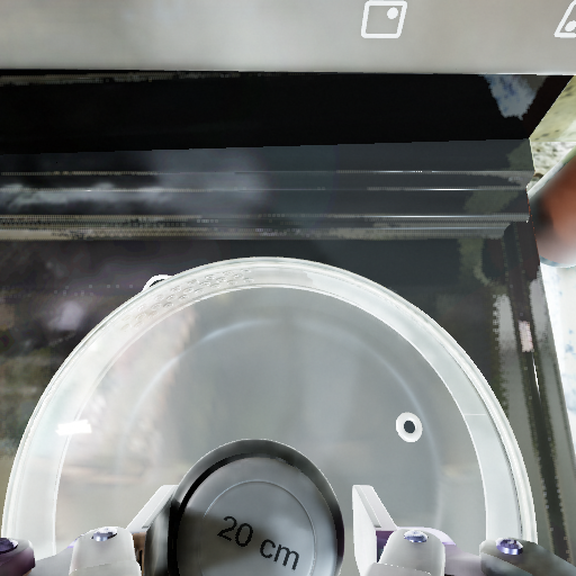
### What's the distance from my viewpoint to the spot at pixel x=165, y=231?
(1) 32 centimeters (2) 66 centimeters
(1)

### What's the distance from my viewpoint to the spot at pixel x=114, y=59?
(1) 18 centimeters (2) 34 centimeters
(1)

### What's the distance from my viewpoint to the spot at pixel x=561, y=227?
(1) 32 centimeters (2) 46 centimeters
(1)

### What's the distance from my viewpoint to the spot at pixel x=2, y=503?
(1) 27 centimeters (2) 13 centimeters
(1)

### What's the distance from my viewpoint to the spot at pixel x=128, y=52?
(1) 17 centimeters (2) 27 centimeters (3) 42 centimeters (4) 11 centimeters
(1)

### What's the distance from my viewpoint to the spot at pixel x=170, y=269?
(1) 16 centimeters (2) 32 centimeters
(2)

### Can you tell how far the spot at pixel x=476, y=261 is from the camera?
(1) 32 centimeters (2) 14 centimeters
(1)

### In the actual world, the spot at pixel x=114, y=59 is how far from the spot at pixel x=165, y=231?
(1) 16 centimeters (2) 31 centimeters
(1)

